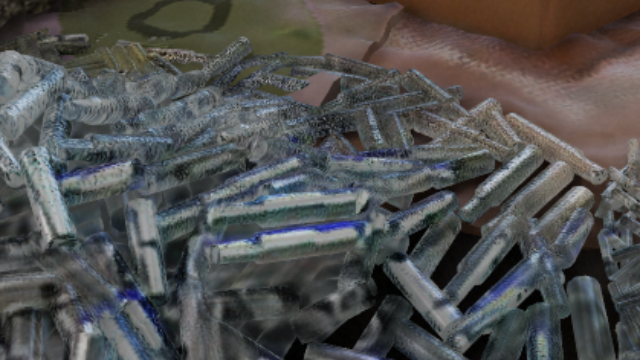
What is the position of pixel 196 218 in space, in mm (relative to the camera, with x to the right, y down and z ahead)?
(-34, 11, 229)

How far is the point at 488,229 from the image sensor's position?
282mm

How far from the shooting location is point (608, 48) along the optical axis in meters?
0.39

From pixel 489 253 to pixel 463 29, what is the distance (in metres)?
0.17

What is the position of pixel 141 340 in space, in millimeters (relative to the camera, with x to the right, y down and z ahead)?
(-42, 38, 194)

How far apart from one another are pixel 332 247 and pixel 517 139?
0.11 m

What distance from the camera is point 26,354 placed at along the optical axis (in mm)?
175

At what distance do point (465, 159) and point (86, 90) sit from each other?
0.14m

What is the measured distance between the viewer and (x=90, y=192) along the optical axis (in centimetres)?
21.2

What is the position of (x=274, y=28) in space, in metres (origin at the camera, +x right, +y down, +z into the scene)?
(-0.024, -0.076, 0.428)

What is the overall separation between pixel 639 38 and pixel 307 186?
20.5cm

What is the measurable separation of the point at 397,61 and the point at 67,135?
19.9 centimetres

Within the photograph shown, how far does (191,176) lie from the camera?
0.25 m

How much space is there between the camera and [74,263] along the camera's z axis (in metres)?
0.20

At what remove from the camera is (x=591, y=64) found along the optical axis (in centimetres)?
37.7

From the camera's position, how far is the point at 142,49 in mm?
402

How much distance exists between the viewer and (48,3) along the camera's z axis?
0.47m
